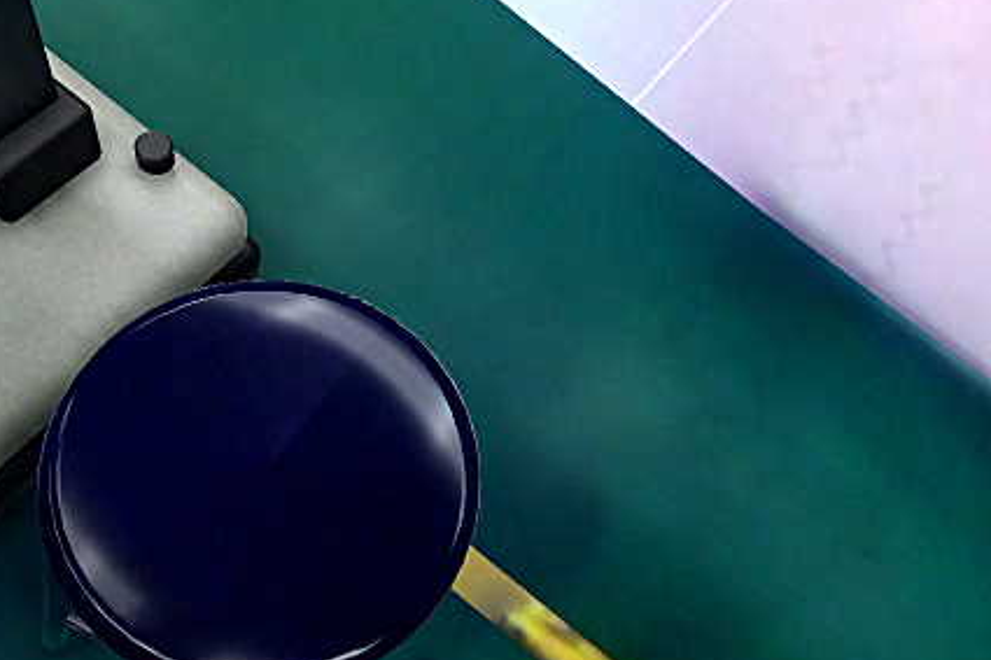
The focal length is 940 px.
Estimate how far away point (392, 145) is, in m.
1.35
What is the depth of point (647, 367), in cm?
130.5
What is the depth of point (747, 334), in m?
1.37
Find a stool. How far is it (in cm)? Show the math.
Position in the image: (292, 441)
Endpoints: (60, 396), (441, 601)
Size in the image = √((441 − 60)² + (601 − 396)²) = 433 px
Physical size ≈ 30.6 cm
Distance from the camera = focal length × physical size / size in the image = 940 × 30.6 / 433 = 66.4 cm
